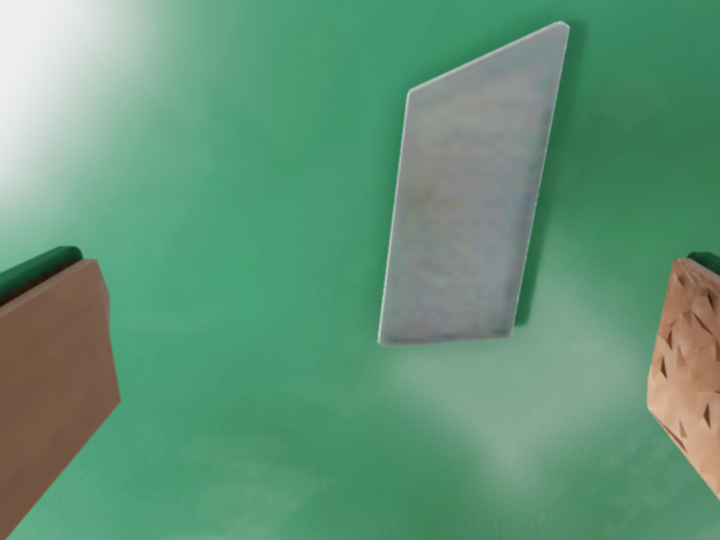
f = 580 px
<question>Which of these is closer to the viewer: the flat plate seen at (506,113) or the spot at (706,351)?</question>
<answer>the spot at (706,351)</answer>
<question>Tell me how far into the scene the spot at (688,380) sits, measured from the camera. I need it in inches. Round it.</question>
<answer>approximately 3 inches</answer>
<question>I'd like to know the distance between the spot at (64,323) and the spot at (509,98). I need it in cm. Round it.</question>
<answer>approximately 10 centimeters</answer>
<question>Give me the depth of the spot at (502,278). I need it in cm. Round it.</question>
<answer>approximately 14 centimeters</answer>
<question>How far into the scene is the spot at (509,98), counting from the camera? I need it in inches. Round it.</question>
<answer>approximately 5 inches</answer>
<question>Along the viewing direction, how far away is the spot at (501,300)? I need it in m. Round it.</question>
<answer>approximately 0.15 meters</answer>
